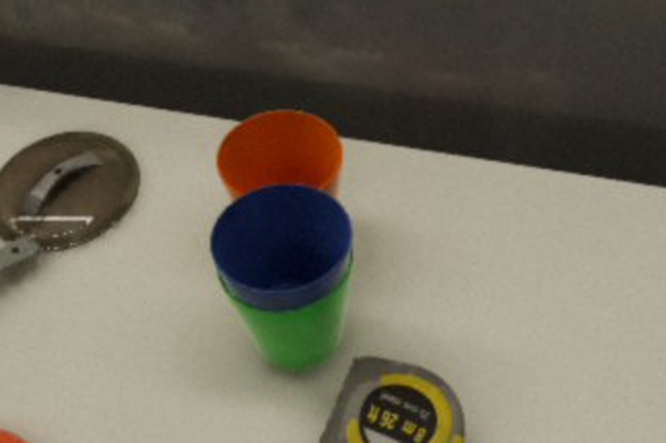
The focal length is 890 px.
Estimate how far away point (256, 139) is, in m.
0.57
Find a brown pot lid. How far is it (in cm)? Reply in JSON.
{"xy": [46, 194], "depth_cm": 62.5}
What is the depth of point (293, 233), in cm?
52.9
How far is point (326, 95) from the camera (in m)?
1.03
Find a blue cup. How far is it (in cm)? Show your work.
Location: (285, 235)
Edge pixels: (210, 247), (350, 247)
Span in the image = 350 - 210 = 140 px
Actual span: about 7.8 cm
Distance from the camera = focal length * actual span / span in the image = 890 * 7.8 / 140 = 49.6 cm
